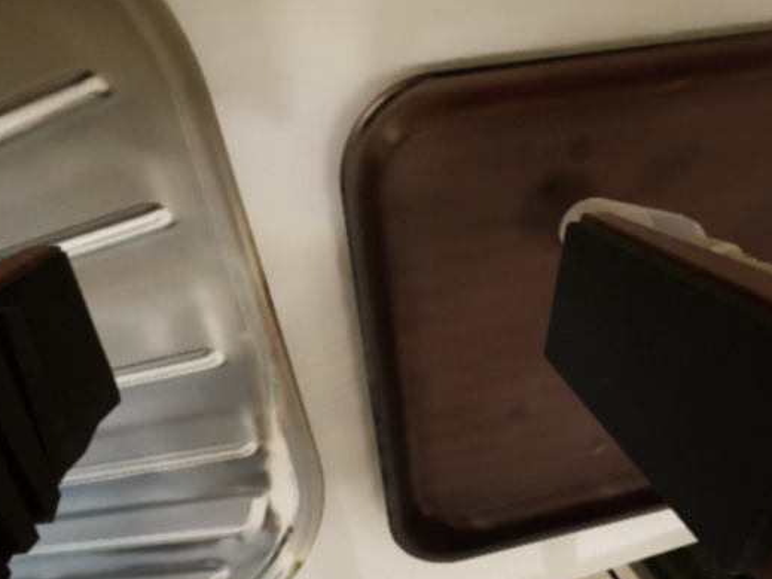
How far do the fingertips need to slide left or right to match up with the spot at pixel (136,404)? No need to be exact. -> It comes to 11 centimetres to the left.
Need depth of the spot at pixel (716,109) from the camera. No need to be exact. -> Somewhere near 22 centimetres.
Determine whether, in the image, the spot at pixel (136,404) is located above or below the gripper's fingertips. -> In the image, the spot at pixel (136,404) is below the gripper's fingertips.
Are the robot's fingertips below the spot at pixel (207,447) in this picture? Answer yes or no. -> No.
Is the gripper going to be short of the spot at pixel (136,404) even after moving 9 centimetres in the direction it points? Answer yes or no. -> yes
